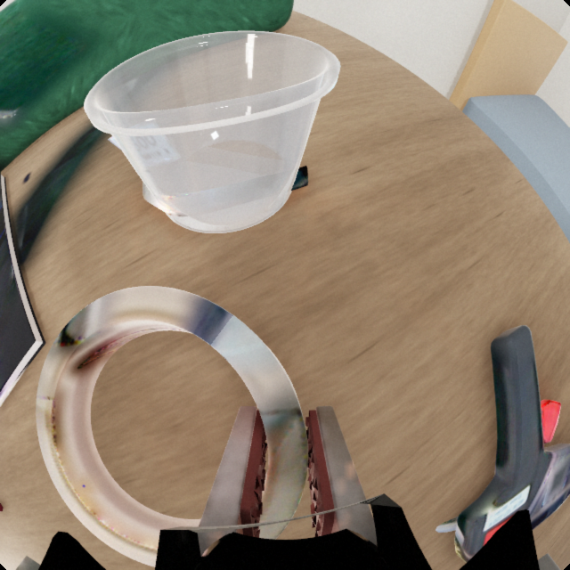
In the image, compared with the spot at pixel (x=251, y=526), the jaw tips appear higher.
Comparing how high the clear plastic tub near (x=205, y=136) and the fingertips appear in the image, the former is higher.
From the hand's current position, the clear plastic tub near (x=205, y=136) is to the left.
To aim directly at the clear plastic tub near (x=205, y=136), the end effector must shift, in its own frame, up.
